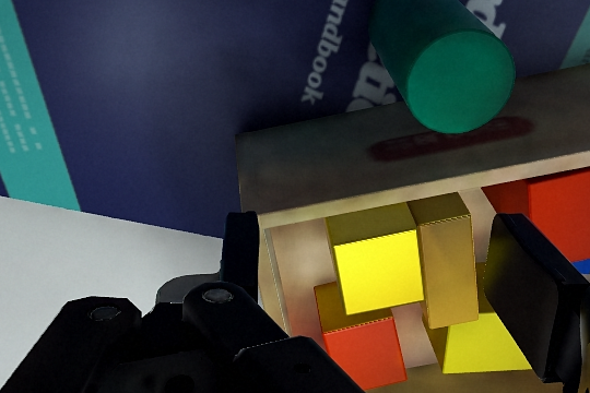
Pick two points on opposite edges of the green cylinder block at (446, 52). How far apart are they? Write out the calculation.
Physical size ≈ 2.9 cm
Edges: (394, 82), (489, 28)
Apparent size = √((489 - 394)² + (82 - 28)²) = 109 px
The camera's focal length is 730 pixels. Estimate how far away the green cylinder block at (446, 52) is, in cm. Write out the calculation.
Distance = focal length × physical size / apparent size = 730 × 2.9 / 109 = 19.4 cm
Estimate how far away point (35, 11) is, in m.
0.242
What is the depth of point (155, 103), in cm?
26.0
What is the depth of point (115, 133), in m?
0.266
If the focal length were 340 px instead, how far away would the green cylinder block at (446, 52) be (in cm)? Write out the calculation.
Distance = focal length × physical size / apparent size = 340 × 2.9 / 109 = 9.0 cm
